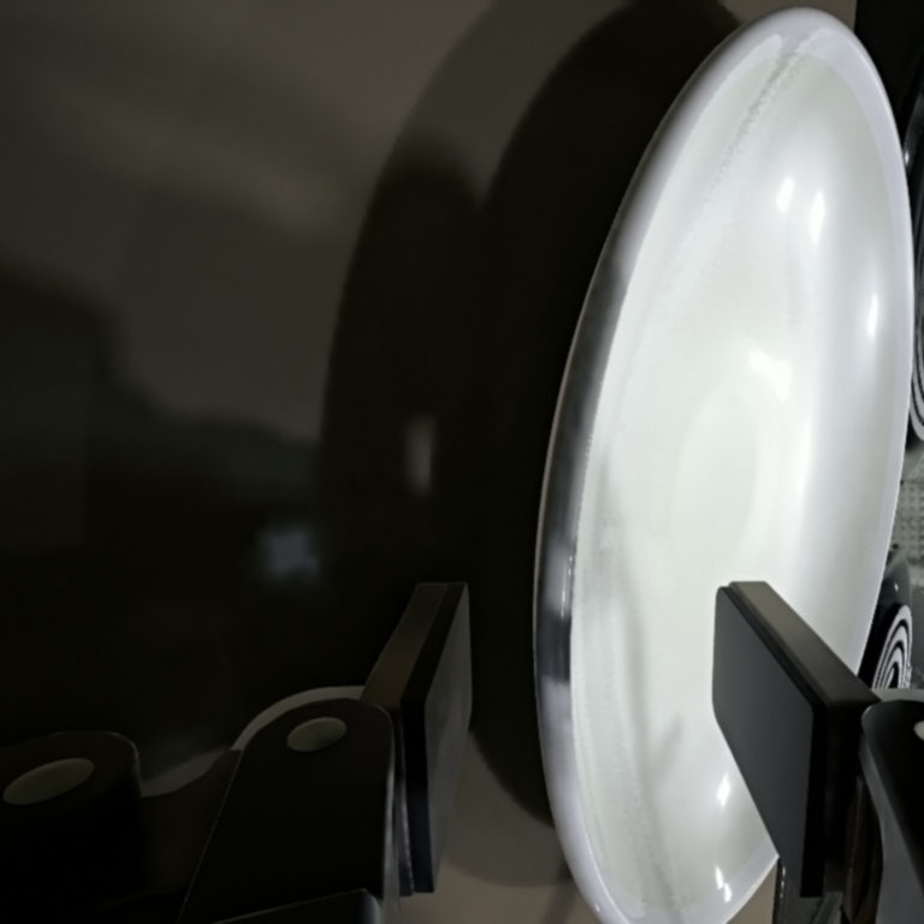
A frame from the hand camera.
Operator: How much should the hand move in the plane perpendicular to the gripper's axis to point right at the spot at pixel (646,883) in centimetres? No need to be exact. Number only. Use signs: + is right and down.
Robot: [+1, +6]
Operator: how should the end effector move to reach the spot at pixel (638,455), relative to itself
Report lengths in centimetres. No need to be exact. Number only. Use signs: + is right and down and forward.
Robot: [+1, -2, +4]
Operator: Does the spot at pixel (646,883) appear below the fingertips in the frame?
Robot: yes
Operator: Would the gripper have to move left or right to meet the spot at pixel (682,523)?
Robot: right
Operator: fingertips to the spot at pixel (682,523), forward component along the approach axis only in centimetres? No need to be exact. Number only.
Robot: 6
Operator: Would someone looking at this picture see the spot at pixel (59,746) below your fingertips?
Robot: yes
